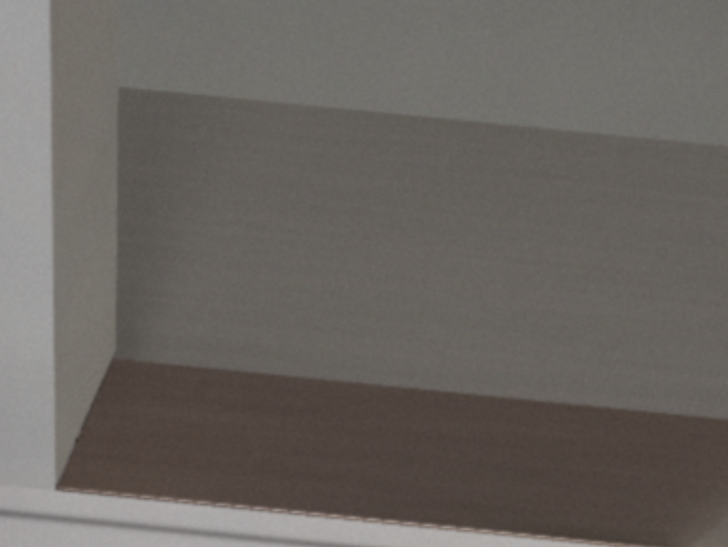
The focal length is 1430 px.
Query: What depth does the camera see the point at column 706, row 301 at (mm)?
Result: 926 mm
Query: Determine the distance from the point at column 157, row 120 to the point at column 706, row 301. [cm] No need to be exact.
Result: 46 cm
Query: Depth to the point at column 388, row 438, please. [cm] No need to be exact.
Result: 65 cm
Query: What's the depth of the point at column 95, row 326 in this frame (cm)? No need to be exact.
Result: 65 cm
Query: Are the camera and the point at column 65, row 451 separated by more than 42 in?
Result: No
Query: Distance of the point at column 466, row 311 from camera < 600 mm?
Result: No
